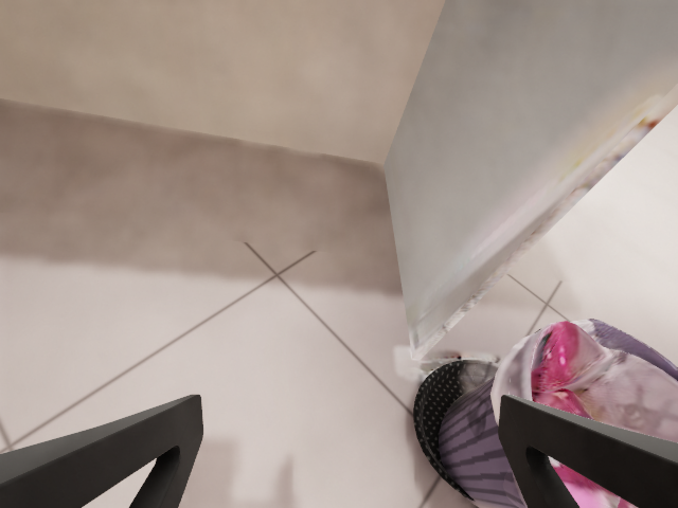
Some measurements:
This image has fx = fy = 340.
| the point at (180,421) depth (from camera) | 87 mm |
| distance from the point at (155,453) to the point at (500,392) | 334 mm |
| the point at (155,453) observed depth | 76 mm |
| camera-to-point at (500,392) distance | 329 mm |
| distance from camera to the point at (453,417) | 495 mm |
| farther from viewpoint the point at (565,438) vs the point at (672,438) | The point at (672,438) |
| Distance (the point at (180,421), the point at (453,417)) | 499 mm |
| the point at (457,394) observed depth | 581 mm |
